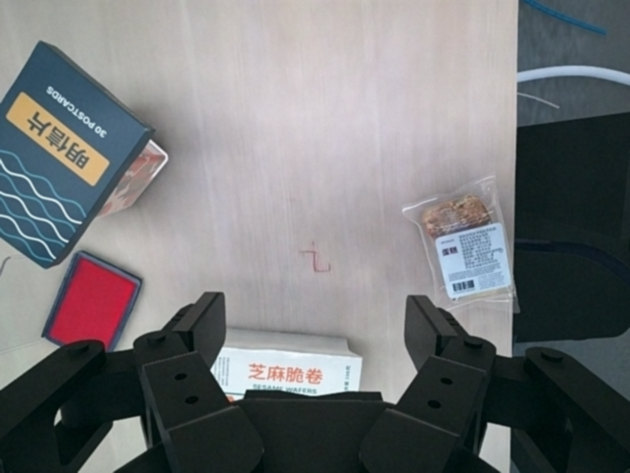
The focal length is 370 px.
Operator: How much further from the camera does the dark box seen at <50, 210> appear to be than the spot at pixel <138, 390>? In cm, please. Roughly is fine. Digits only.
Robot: 19
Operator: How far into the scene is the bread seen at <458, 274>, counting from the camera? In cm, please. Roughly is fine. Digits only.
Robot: 38
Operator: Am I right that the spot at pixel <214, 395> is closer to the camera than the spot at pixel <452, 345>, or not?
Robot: Yes
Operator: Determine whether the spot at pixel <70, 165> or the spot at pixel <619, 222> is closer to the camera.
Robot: spot at pixel <70, 165>
